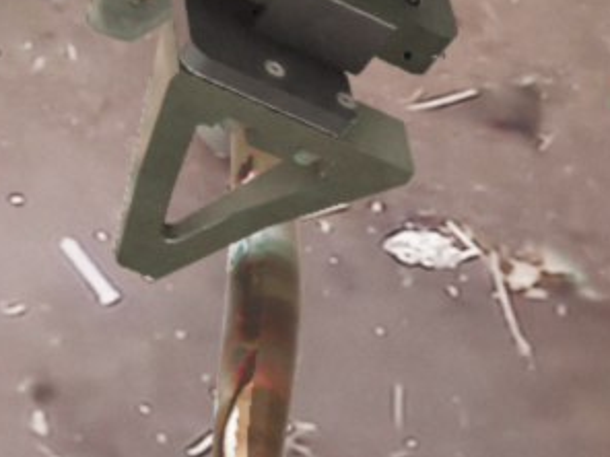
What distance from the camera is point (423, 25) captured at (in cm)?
69.4

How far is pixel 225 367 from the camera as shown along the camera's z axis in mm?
1063

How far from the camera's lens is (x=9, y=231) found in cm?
120.6

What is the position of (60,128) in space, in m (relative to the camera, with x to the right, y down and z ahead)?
(-0.106, -0.043, 1.257)

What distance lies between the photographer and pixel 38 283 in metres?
1.188

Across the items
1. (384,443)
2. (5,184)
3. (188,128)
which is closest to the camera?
(188,128)

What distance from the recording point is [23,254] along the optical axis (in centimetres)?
119.8

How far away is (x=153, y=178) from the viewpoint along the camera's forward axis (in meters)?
0.707

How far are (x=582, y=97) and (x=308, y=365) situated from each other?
0.718 feet

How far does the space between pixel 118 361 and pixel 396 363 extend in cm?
11.5

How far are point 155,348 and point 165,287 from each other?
36 mm

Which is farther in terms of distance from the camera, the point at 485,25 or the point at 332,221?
the point at 485,25

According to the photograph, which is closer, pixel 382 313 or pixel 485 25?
pixel 382 313

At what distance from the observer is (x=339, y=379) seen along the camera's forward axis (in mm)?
1175

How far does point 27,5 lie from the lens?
131.3 cm

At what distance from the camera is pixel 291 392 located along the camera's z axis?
1.062 meters

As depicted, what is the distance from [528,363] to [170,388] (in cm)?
15.0

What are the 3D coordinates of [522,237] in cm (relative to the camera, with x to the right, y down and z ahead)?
(9.4, 0.4, 124.9)

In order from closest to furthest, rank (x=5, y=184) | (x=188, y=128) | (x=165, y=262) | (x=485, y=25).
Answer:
(x=188, y=128)
(x=165, y=262)
(x=5, y=184)
(x=485, y=25)

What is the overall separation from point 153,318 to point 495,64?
0.770 feet

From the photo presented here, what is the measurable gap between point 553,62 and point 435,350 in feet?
0.650

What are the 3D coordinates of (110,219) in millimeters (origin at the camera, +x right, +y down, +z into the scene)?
(-82, -4, 1222)

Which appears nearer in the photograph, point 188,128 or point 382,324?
point 188,128
